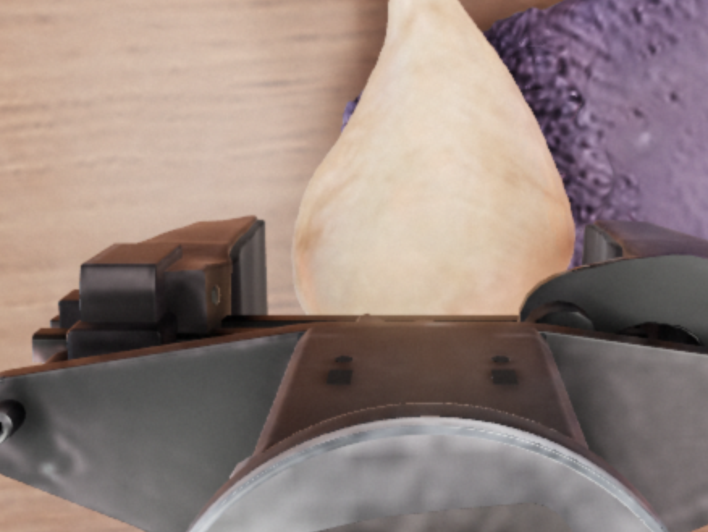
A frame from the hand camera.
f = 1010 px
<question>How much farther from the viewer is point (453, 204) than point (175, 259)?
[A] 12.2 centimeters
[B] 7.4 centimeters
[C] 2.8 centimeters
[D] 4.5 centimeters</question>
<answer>[C] 2.8 centimeters</answer>
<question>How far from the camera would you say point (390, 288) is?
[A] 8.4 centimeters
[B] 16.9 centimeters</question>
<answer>[B] 16.9 centimeters</answer>
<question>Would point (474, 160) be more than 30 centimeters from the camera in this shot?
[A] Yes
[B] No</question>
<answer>[B] No</answer>
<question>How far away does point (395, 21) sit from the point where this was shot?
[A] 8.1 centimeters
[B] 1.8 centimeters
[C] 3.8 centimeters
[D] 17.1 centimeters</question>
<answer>[D] 17.1 centimeters</answer>
